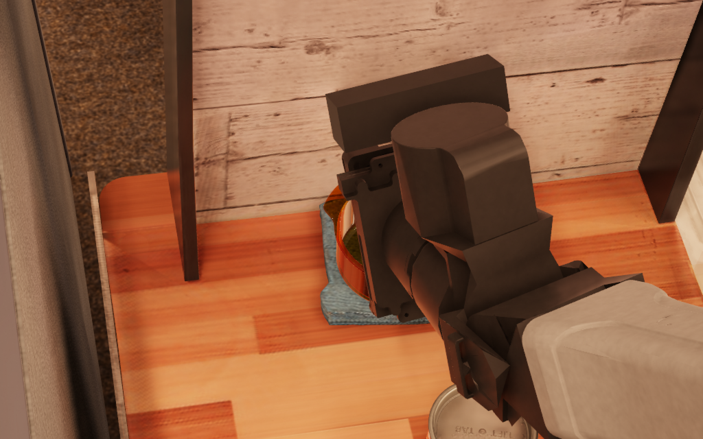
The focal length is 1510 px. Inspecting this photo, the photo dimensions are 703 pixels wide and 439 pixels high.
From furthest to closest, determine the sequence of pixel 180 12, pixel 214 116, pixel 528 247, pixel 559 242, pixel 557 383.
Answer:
pixel 559 242
pixel 214 116
pixel 180 12
pixel 528 247
pixel 557 383

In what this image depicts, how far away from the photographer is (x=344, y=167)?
842 mm

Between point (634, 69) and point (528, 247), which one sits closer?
point (528, 247)

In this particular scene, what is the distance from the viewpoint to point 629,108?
101.8 centimetres

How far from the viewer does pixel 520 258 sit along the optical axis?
71.4cm

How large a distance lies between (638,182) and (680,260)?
7.0 centimetres

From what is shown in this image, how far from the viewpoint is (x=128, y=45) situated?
1.81 metres

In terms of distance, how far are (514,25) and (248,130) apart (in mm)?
178

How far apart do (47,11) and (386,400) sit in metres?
1.03

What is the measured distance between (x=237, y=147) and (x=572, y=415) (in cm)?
38.7

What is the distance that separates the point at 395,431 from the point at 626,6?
299 millimetres

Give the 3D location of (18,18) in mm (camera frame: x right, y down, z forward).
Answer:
(-250, -151, 1133)

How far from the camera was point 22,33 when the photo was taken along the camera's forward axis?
1.17m

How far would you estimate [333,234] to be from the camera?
101.3 centimetres

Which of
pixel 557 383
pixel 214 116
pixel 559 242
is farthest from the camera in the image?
pixel 559 242

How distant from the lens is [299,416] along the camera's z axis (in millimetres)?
941

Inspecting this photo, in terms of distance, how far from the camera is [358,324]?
0.98 m

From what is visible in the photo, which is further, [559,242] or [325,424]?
[559,242]

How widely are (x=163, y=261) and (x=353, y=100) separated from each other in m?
0.28

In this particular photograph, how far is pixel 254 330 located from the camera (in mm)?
975

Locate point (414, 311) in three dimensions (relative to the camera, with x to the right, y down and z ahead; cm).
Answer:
(3.6, 5.2, 85.5)

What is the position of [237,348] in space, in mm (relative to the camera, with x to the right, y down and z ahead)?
(-73, 83, 966)
